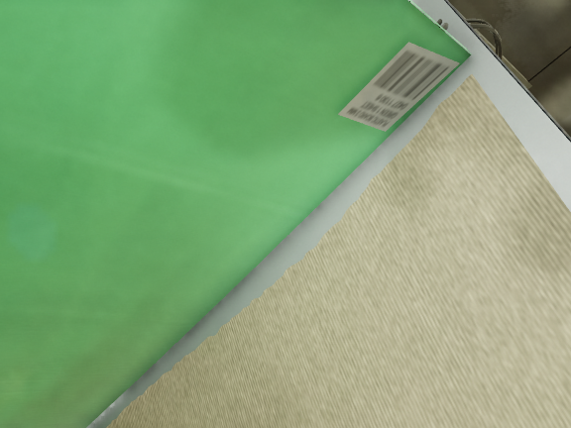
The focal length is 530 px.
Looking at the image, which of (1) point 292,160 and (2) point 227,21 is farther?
(1) point 292,160

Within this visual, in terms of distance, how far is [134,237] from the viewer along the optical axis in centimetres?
20.3

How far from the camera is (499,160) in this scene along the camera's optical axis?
0.587 feet

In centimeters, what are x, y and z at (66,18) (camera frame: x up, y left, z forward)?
(4.7, 5.3, 12.8)

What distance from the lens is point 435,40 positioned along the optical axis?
0.180m

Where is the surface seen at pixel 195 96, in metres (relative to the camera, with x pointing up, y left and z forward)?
(0.036, 0.027, 0.161)

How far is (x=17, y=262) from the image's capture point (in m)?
0.191

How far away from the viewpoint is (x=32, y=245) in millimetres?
187

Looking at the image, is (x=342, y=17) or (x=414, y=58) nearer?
(x=342, y=17)

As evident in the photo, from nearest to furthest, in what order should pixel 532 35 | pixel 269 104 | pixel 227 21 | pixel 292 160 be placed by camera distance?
pixel 227 21, pixel 269 104, pixel 292 160, pixel 532 35

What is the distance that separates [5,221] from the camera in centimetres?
17.3

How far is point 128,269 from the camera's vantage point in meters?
0.219

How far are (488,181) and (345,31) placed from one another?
0.071m

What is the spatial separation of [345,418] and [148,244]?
0.103m

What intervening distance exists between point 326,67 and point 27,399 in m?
0.234

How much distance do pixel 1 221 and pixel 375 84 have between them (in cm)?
13.3

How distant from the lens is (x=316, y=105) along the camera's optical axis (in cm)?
18.3

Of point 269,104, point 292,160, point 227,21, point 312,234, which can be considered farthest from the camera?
point 312,234

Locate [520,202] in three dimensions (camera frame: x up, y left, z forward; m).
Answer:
(0.004, -0.077, 0.171)

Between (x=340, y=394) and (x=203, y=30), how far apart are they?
0.144 m

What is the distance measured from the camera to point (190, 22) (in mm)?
141

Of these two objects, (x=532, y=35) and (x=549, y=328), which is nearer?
(x=549, y=328)

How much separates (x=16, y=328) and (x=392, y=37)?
19.0cm
